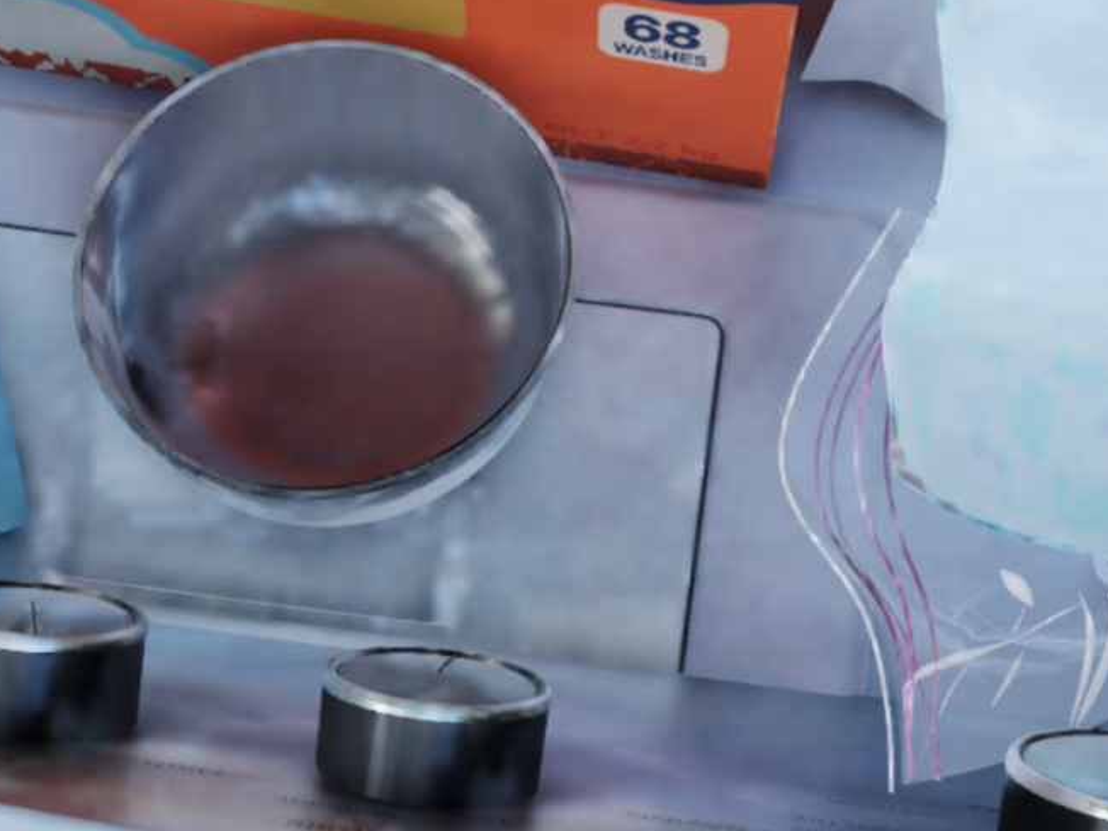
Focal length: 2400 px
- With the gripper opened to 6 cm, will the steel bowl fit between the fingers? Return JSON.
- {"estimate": false}
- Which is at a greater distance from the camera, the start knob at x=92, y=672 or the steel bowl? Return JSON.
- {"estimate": "steel bowl"}
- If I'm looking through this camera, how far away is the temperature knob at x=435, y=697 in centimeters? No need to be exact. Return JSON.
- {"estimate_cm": 48}
